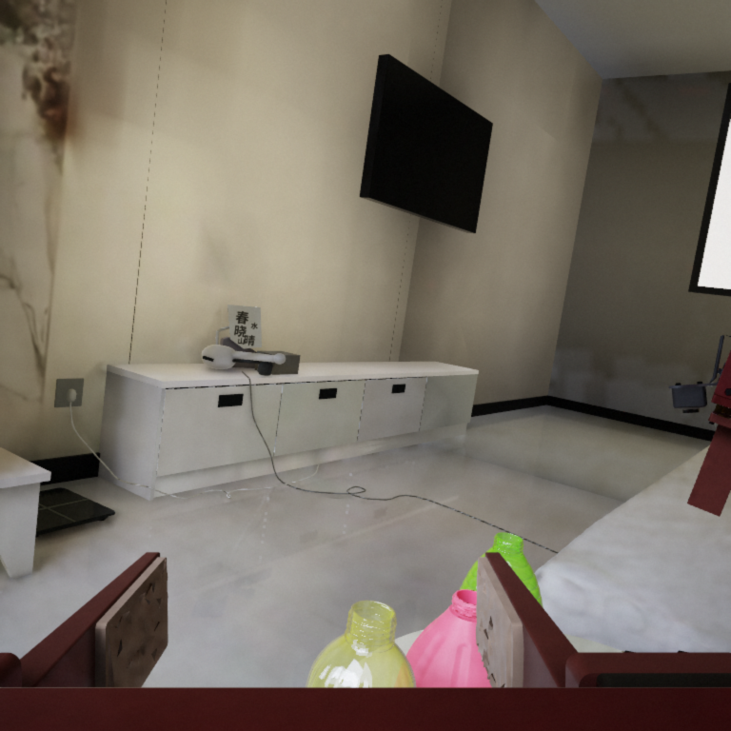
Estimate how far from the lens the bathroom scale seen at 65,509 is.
186.1 cm

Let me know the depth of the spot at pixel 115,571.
159.1 cm

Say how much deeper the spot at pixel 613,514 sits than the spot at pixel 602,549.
17.5 cm

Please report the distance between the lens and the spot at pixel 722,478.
50.3 cm

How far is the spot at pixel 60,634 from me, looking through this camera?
12.0 cm

